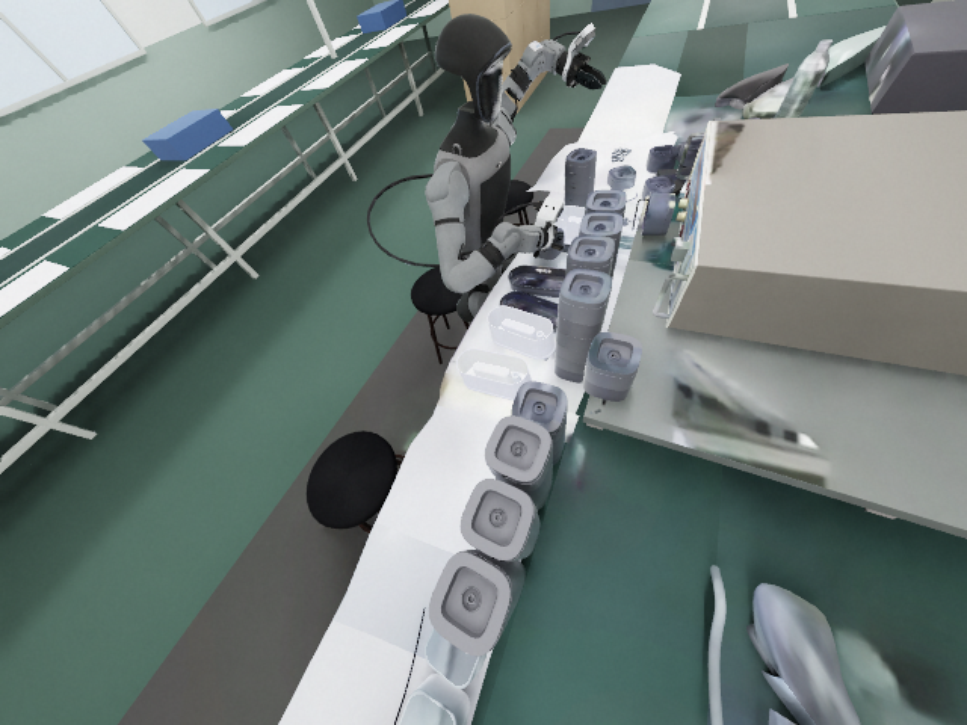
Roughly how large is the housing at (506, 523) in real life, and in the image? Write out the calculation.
Actual size: about 8.2 cm
Edges: (467, 504), (531, 536)
Size in the image = sqrt((531 - 467)^2 + (536 - 504)^2) = 72 px
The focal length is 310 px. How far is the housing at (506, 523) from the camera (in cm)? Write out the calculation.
Distance = focal length * actual size / size in the image = 310 * 8.2 / 72 = 35.3 cm
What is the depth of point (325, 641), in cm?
53.8
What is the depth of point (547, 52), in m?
0.85
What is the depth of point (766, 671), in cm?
42.9
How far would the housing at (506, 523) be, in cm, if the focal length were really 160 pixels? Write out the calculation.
Distance = focal length * actual size / size in the image = 160 * 8.2 / 72 = 18.2 cm
